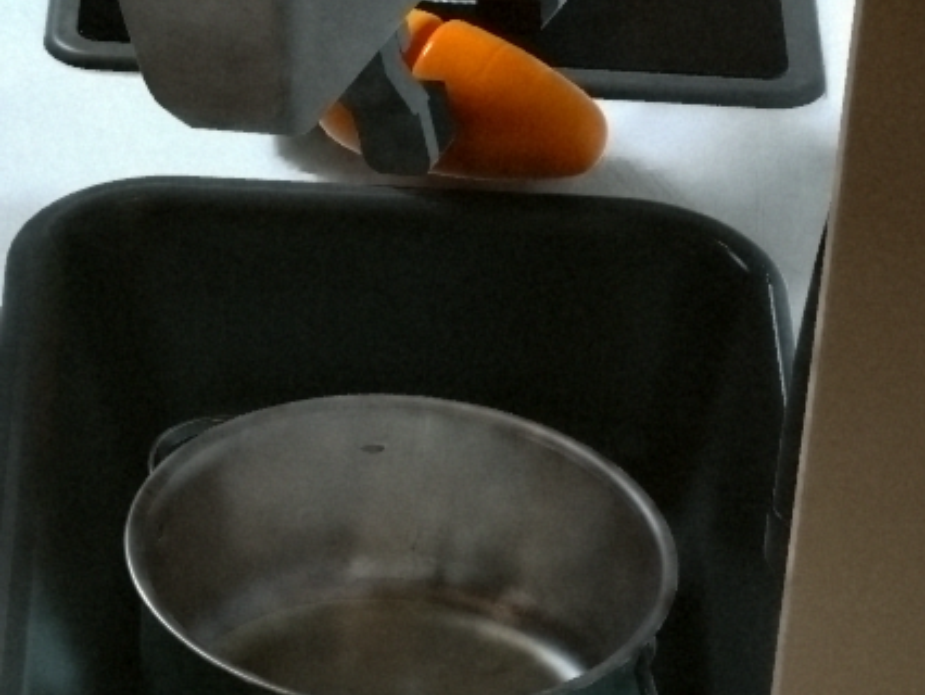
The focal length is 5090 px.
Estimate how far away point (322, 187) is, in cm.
120.3
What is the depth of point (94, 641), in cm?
112.5
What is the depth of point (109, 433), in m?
1.193
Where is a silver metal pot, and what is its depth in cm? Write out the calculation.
Pixel: (498, 570)
Opposite edges: (132, 583), (672, 603)
Size in pixels = √((672 − 132)² + (603 − 583)²) = 540 px
Actual size ≈ 11.6 cm
Depth = focal length × actual size ÷ size in pixels = 5090 × 11.6 ÷ 540 = 109.3 cm
